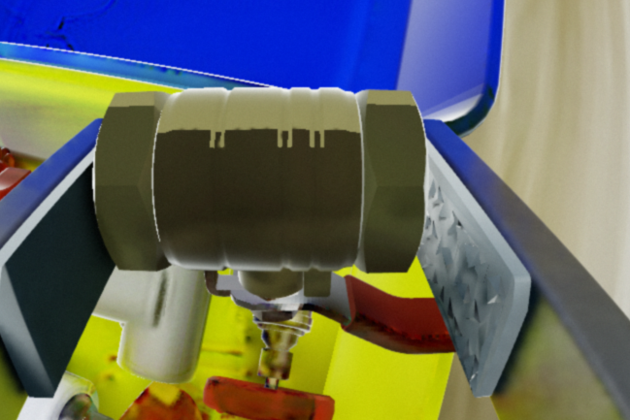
- In which direction and by how much should the end effector translate sideways to align with the brass valve at (228, 396)?
- left: 1.7 cm
- Vertical offset of the brass valve at (228, 396) w.r.t. gripper axis, gripper frame.
A. up: 8.9 cm B. down: 8.9 cm
- B.
- How far in front of the end effector tip, along its axis, is the brass valve at (228, 396)?
- 1.9 cm
